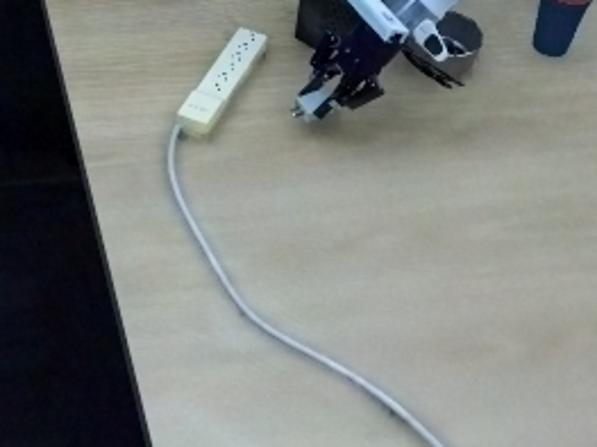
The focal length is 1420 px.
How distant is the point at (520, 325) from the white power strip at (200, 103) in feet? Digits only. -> 1.9
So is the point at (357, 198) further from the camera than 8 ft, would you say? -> No.
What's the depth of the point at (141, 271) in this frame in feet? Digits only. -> 6.2
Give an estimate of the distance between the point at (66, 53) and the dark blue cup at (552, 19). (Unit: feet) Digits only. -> 2.6
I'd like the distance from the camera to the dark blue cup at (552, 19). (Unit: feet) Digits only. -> 7.5
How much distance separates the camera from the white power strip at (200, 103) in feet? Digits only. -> 6.9
